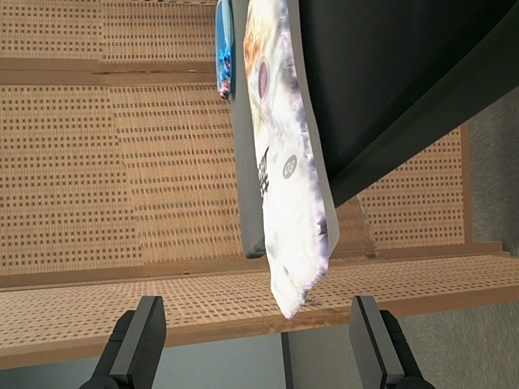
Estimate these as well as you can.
The up/down move of the end effector in its own frame that lines it up with the white snack bag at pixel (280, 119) is 5.8cm up.
The axial distance from the jaws to the white snack bag is 7.0cm.
The axial distance from the jaws to the spot at pixel (254, 28) is 12.0cm.
Measured from the fingertips, the spot at pixel (250, 222) is 38.6cm away.
To reach the white snack bag, the hand has to go right.
